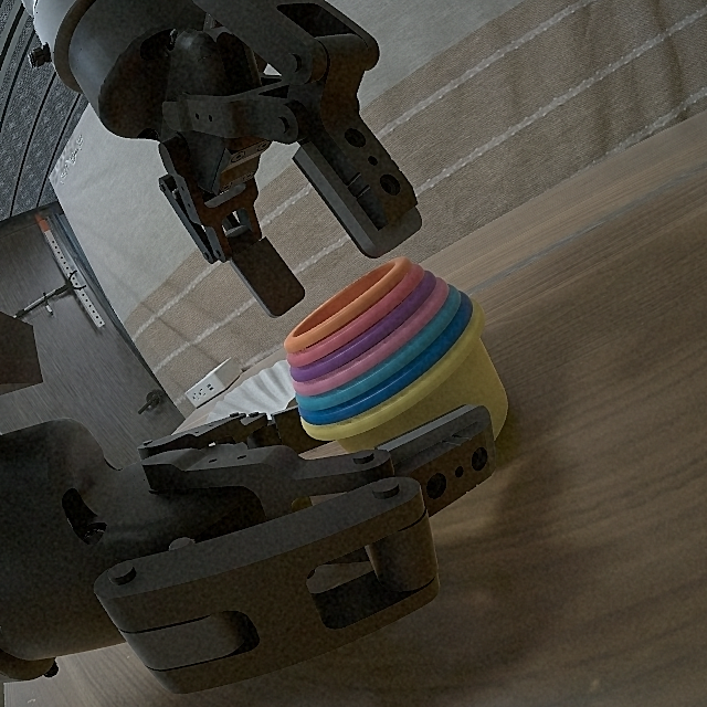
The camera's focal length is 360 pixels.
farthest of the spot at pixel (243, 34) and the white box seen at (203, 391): The white box seen at (203, 391).
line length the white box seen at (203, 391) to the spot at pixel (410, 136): 25.6 inches.
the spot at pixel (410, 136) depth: 19.0 inches.
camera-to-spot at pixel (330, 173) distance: 3.4 inches.
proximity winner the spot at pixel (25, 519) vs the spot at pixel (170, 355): The spot at pixel (25, 519).
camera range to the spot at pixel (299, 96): 3.0 inches.
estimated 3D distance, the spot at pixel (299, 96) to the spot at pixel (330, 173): 0.9 inches.
